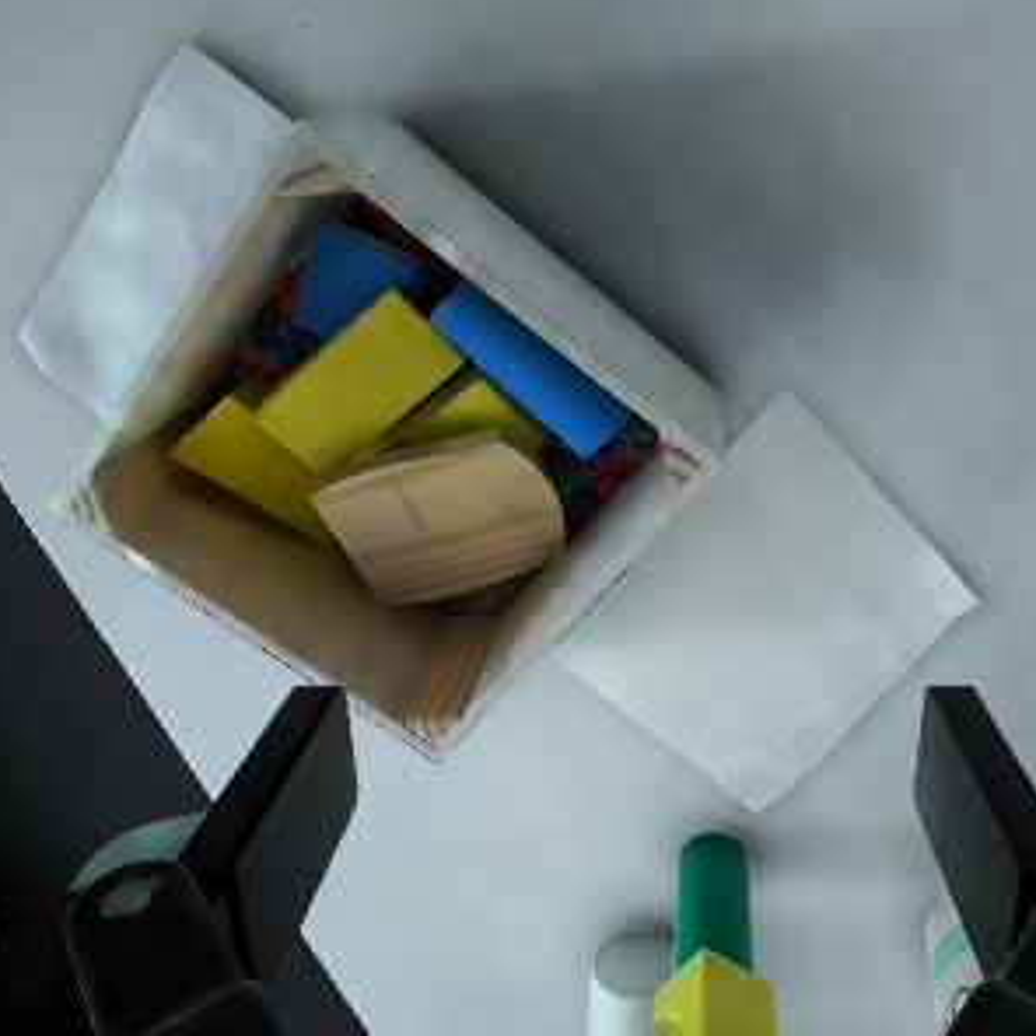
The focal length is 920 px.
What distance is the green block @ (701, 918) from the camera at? Around 33 cm
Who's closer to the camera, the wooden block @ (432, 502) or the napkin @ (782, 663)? The wooden block
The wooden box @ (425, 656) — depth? Around 31 cm
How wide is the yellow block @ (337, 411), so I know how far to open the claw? Around 3 cm
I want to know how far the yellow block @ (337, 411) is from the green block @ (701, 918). Around 22 cm
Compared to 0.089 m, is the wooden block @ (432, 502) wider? No
